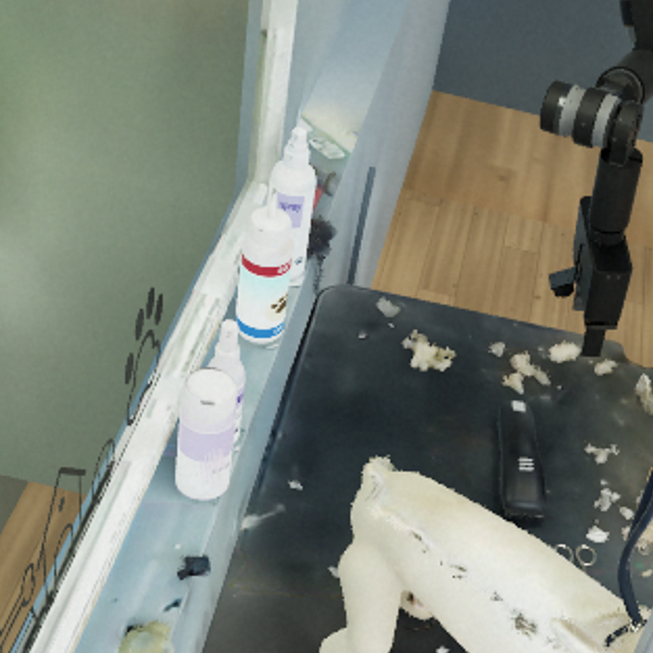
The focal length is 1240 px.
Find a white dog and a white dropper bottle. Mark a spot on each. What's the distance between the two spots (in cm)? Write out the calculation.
White dog: pixel (395, 558), depth ≈ 108.4 cm
White dropper bottle: pixel (261, 293), depth ≈ 126.9 cm
Difference in the image plane ≈ 29.0 cm
Depth difference = 126.9 − 108.4 = 18.5 cm
Distance = √(difference in the image plane² + depth difference²) = √(29.0² + 18.5²) = 34.4 cm
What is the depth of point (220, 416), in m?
1.083
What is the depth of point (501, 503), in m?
1.378
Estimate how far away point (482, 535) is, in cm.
106.4
